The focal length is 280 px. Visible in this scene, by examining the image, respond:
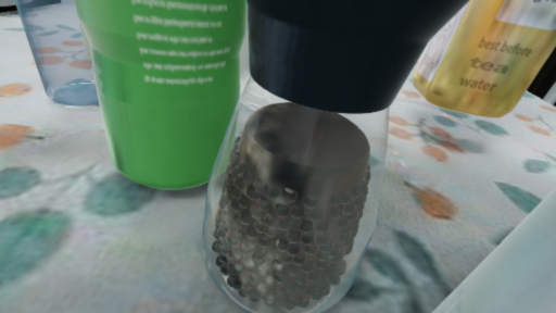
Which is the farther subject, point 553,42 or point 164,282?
point 553,42

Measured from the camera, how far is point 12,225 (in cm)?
10.7

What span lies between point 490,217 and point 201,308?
15.7cm

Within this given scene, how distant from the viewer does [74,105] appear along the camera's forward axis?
0.601 feet

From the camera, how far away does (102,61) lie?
99 millimetres

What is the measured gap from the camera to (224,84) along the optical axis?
0.371 feet

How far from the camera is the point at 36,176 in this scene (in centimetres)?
12.9

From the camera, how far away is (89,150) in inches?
5.89

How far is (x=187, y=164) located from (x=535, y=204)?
0.207m

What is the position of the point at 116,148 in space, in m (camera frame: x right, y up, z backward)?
(-0.069, 0.003, -0.119)

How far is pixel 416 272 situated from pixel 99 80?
149 mm

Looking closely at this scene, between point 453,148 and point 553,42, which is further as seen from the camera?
point 453,148

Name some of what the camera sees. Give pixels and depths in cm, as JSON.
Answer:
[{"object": "small jar", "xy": [291, 224], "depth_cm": 6.7}]

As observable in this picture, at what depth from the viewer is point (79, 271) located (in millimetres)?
97

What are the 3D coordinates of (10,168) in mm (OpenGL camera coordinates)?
(-125, -6, -130)

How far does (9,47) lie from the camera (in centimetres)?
24.4

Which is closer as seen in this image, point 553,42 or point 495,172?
point 553,42

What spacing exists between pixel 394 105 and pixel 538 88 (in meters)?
0.936
